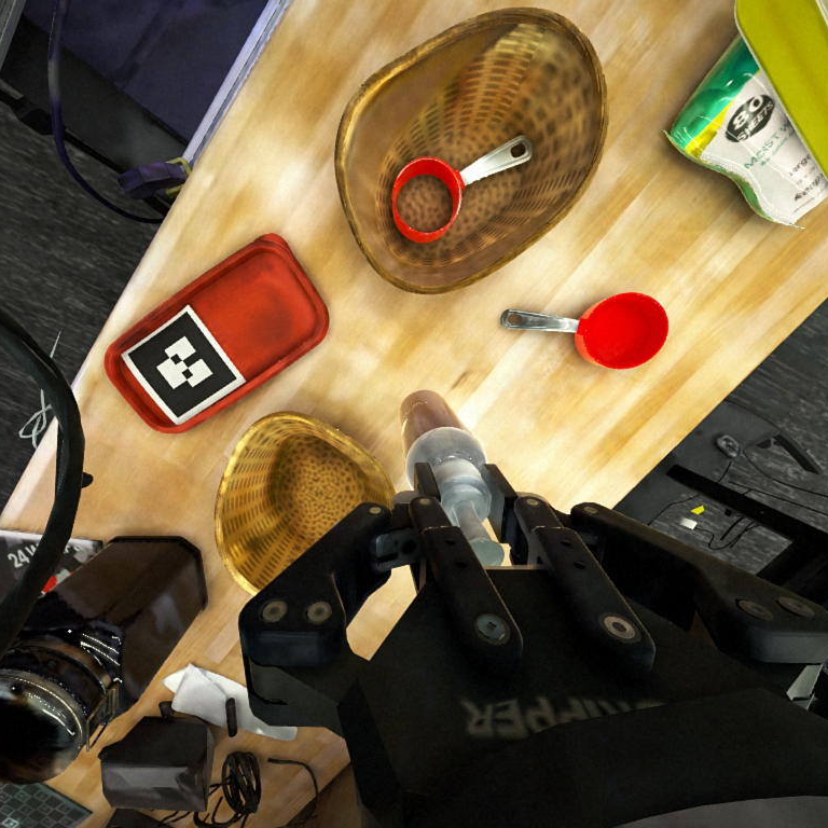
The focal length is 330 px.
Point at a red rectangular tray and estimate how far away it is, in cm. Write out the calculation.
Pixel: (266, 320)
Edge pixels: (126, 400), (309, 278)
Span in the image = √((309 - 126)² + (400 - 278)²) = 220 px
Physical span ≈ 24.3 cm
Depth = focal length × physical span / span in the image = 330 × 24.3 / 220 = 36.5 cm
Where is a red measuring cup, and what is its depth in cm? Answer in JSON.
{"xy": [639, 334], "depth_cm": 34.2}
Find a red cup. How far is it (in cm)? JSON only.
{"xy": [494, 161], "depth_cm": 28.9}
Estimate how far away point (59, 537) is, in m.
0.09
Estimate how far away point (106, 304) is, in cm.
128.3
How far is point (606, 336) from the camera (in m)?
0.35
